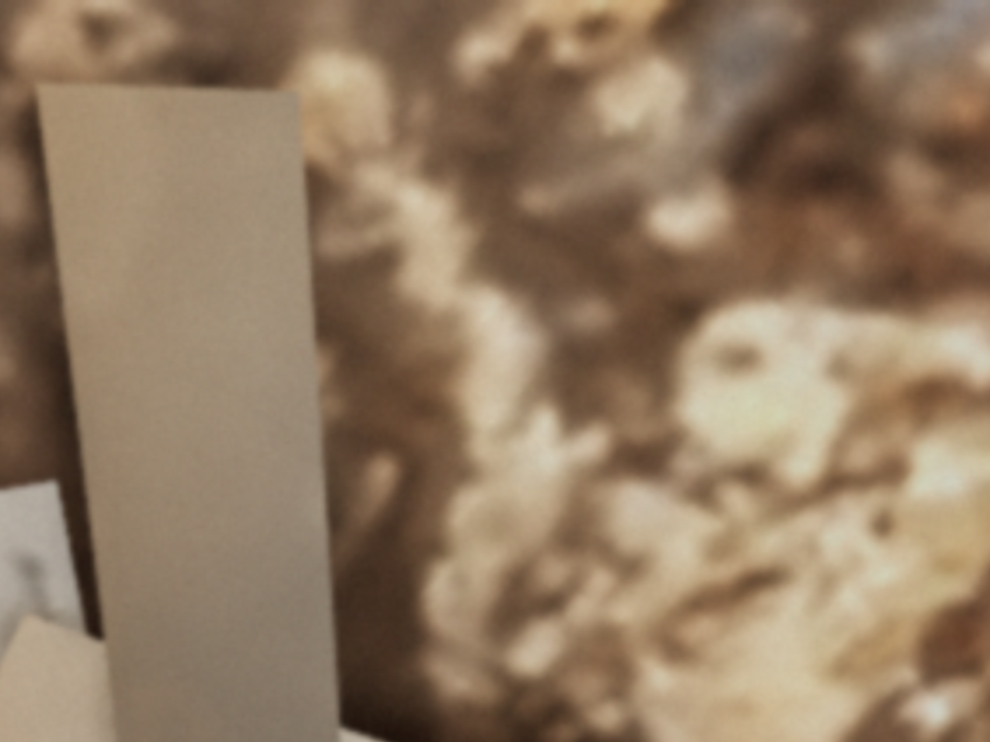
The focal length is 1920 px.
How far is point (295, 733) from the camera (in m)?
0.201
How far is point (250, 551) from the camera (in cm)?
19.4
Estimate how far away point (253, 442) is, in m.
0.189
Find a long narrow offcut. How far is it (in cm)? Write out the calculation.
Position in the image: (239, 645)
Opposite edges: (102, 608), (331, 593)
Size in pixels = sqrt((331 - 102)^2 + (608 - 593)^2) = 229 px
Real size: about 2.4 cm
Distance = focal length * real size / size in pixels = 1920 * 2.4 / 229 = 20.1 cm
